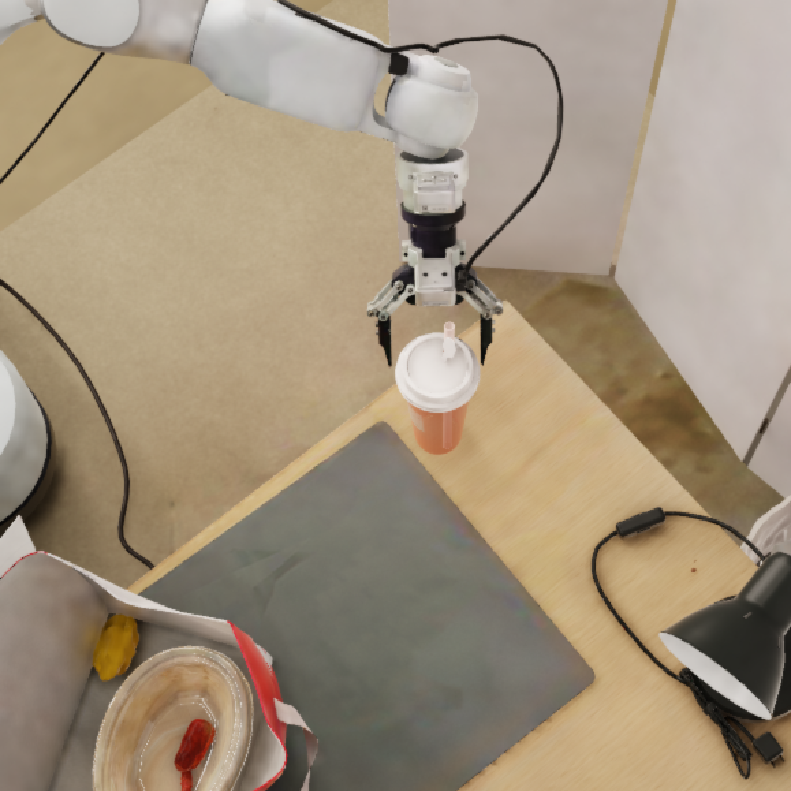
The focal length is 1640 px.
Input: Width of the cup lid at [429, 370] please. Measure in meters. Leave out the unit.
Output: 0.09
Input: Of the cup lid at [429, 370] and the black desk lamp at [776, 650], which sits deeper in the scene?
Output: cup lid
